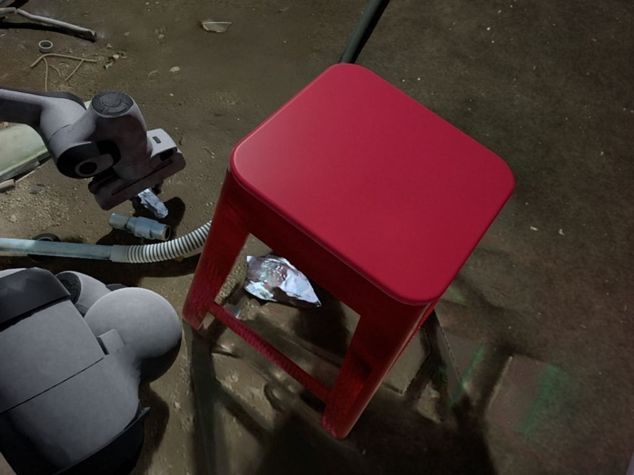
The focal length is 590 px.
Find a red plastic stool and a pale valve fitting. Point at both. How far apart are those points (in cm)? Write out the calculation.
Red plastic stool: pixel (415, 224), depth ≈ 78.8 cm
Pale valve fitting: pixel (138, 227), depth ≈ 124.2 cm
Offset across the image ≈ 51.2 cm
Depth offset = 124.2 − 78.8 = 45.4 cm
Straight-line distance = √(offset across the image² + depth offset²) = √(51.2² + 45.4²) = 68.4 cm
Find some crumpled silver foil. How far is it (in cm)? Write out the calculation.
Pixel: (277, 275)
Edge pixels: (246, 272), (311, 287)
Size in pixels = √((311 − 246)² + (287 − 272)²) = 67 px
True size ≈ 14.0 cm
Distance from the camera = focal length × true size / size in pixels = 590 × 14.0 / 67 = 123.3 cm
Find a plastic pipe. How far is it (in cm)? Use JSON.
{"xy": [75, 251], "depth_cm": 121.4}
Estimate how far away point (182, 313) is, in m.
1.162
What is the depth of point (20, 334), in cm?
47.7
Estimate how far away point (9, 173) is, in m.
1.357
